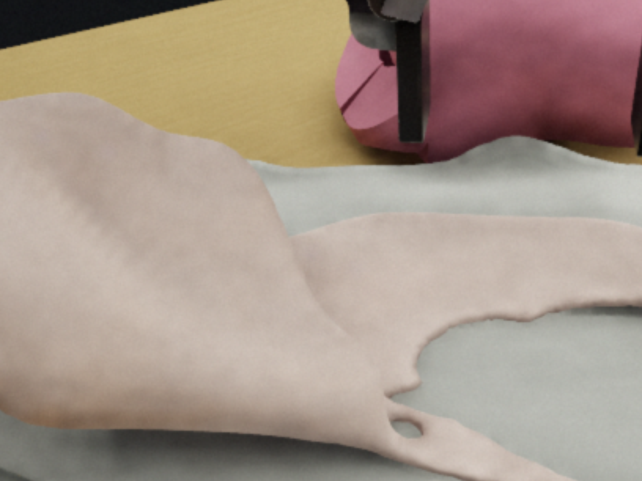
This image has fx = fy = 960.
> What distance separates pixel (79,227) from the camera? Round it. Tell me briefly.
From where the picture was taken, pixel (79,227) is about 0.16 metres away.
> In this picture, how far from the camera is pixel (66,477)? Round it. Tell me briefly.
In this image, the depth of pixel (66,477) is roughly 0.18 metres.
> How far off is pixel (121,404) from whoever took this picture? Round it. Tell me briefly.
The depth of pixel (121,404) is 0.16 metres.
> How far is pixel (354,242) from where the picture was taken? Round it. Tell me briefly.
From the viewpoint of this photo, pixel (354,242) is 0.23 metres away.
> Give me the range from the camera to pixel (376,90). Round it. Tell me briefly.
The range from the camera to pixel (376,90) is 0.33 metres.
